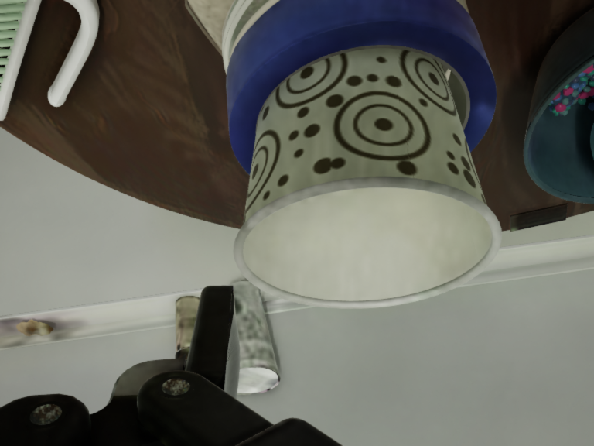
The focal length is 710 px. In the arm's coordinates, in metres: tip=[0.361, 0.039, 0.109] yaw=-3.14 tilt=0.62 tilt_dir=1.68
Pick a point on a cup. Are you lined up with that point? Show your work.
Cup: pixel (375, 203)
Going straight down, the gripper lands at: (362, 27)
Error right in the image ≈ 0.012 m
Error up in the image ≈ -0.081 m
Image right, in the arm's axes = (cos(yaw), sin(yaw)) = (cos(-3.14), sin(-3.14)) = (-1.000, -0.002)
Image up, in the arm's axes = (-sin(yaw), cos(yaw)) = (0.002, -1.000)
Move = error right × image right + error up × image up = 0.012 × (-1.000, -0.002) + (-0.081) × (0.002, -1.000) = (-0.012, 0.081) m
Goal = tip + move = (0.361, 0.039) + (-0.012, 0.081) = (0.349, 0.120) m
Distance to move = √((-0.012)² + 0.081²) = 0.082 m
Lined up (within 0.02 m)? 0.082 ≥ 0.02, so no
